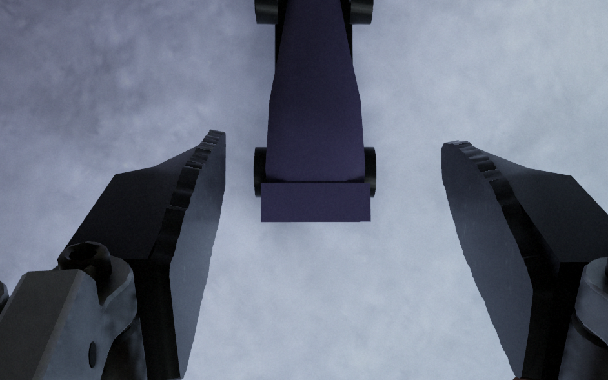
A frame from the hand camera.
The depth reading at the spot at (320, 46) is 170 millimeters.
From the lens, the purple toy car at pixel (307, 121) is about 164 millimeters away.
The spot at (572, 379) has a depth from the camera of 75 millimeters.
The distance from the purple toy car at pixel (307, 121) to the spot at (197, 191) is 71 millimeters.
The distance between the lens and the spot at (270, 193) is 162 millimeters.
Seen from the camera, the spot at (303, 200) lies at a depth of 162 millimeters.
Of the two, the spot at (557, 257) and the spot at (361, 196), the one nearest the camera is the spot at (557, 257).
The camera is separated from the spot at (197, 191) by 97 millimeters.
